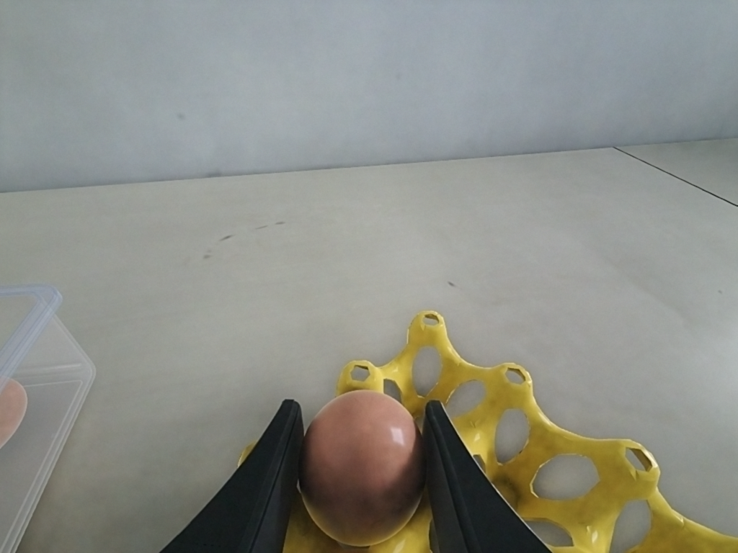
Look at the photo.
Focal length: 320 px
Checking: how far is the point at 181,444 from my camera right now?
A) 4.1 inches
B) 6.2 inches
Answer:
B
farther from camera: the yellow tray at 672,528 or the point at 55,114?
A) the point at 55,114
B) the yellow tray at 672,528
Answer:
A
I'd like the distance from the camera to the point at 560,8.
A) 4.4 inches
B) 7.7 inches
C) 13.6 inches
Answer:
C
